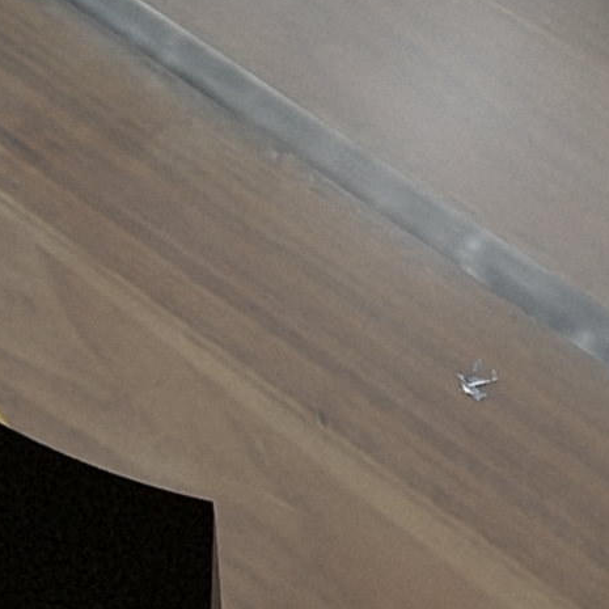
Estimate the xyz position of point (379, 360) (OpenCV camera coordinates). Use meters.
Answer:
(0.020, 0.015, 0.304)

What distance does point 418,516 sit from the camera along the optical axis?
280 millimetres

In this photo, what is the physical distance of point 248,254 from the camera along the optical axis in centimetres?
32.1

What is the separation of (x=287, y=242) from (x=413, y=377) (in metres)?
0.055

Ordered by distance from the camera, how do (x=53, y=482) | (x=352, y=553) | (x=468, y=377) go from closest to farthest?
(x=53, y=482) → (x=352, y=553) → (x=468, y=377)

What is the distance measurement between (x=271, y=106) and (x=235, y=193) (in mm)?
37

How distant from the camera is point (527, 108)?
0.362 meters

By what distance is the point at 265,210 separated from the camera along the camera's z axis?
12.99 inches

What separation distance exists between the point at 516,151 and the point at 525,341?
0.232 feet

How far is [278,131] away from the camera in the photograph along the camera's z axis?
0.347 metres

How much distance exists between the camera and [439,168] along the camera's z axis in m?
0.345

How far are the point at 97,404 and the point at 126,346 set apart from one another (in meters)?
0.019

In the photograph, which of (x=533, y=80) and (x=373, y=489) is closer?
(x=373, y=489)

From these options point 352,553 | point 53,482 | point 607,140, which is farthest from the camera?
point 607,140

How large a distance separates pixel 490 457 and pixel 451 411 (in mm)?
16

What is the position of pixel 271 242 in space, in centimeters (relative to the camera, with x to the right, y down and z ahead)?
(-0.9, -1.8, 32.4)

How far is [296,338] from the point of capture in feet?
1.005

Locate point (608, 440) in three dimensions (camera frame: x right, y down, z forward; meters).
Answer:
(0.081, 0.036, 0.296)

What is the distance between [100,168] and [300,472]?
112 millimetres

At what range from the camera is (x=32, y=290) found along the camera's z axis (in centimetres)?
30.8

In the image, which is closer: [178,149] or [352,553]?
[352,553]

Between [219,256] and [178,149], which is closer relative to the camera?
[219,256]

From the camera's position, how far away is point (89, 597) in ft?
0.061
